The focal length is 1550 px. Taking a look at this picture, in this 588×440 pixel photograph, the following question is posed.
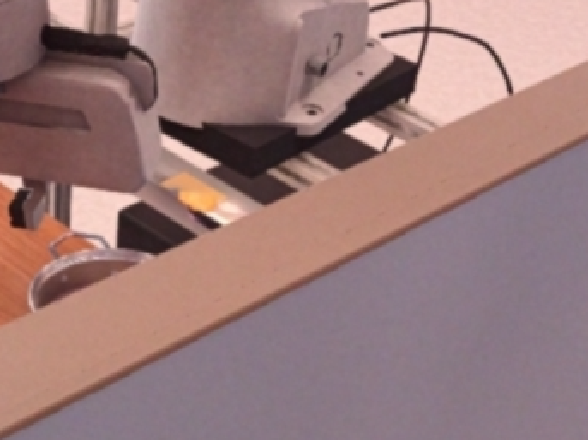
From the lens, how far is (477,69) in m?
2.75

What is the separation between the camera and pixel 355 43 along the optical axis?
120.0cm

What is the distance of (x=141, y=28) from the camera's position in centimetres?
113.4

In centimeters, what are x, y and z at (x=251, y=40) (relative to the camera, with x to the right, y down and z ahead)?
(-3.0, -12.6, 108.5)

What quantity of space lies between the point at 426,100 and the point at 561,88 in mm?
1852

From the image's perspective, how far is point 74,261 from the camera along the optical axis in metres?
0.93

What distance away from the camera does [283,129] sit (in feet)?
3.65

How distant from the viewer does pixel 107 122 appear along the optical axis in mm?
806

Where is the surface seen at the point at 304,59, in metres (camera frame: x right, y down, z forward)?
(0.007, -0.116, 1.122)

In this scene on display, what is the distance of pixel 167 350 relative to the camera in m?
0.57

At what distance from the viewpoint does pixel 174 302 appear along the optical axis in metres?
0.59

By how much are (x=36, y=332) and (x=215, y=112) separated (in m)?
0.55

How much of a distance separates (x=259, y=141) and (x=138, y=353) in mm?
541

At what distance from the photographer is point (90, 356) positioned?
1.832ft

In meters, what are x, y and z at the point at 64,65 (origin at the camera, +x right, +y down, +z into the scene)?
(-0.119, -0.080, 0.802)
